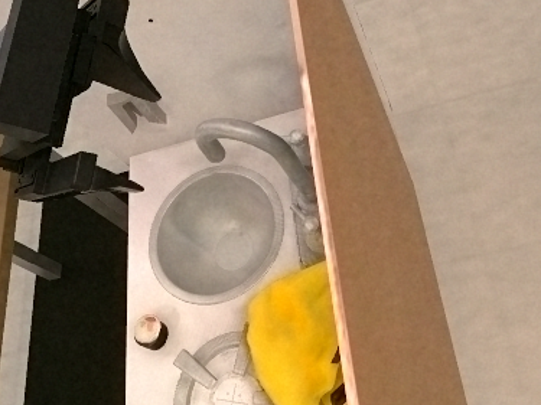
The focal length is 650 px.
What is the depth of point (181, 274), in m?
0.739
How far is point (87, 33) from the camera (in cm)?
37.1
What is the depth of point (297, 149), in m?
0.677
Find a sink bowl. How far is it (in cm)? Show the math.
Position in the image: (244, 211)
Endpoints: (163, 288), (269, 181)
Size in the image = √((269 - 163)² + (288 - 181)²) = 151 px
True size ≈ 16.3 cm
Distance = focal length × true size / size in the image = 650 × 16.3 / 151 = 70.2 cm
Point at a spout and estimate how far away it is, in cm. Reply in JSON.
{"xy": [284, 157], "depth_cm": 58.7}
